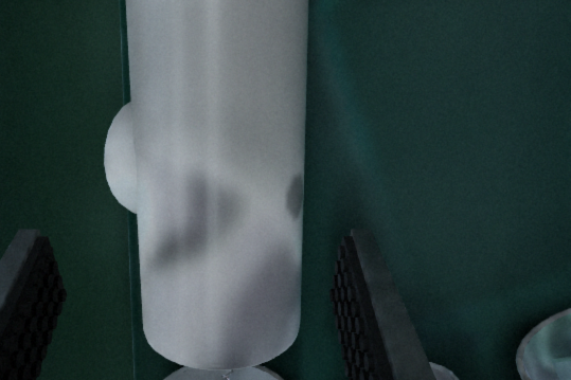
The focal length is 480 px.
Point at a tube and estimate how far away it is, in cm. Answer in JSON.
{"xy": [229, 231], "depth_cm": 11.1}
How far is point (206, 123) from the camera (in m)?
0.105
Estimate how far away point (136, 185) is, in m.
0.124
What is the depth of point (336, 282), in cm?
11.2
